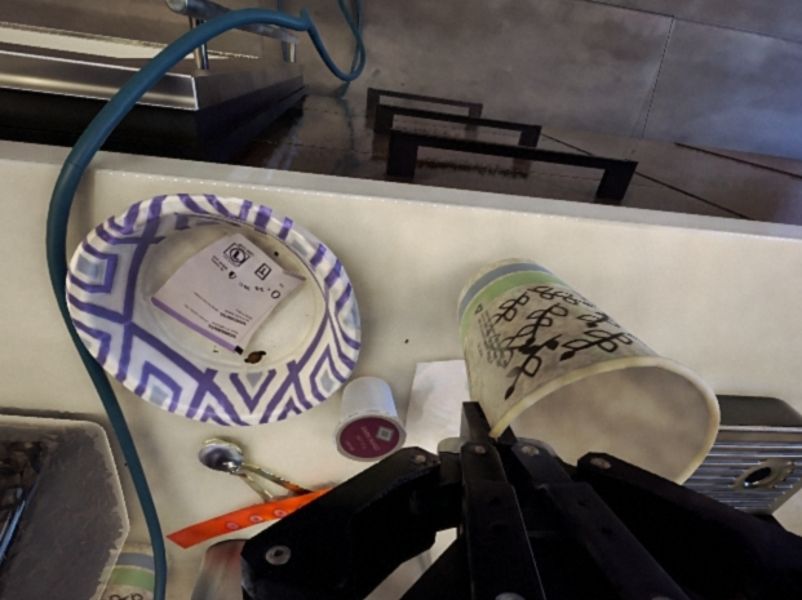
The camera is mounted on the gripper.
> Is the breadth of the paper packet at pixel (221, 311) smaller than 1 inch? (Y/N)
N.
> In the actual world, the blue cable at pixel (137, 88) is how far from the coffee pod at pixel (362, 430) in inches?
About 9.0 inches.
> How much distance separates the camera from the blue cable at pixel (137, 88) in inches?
About 8.3 inches.
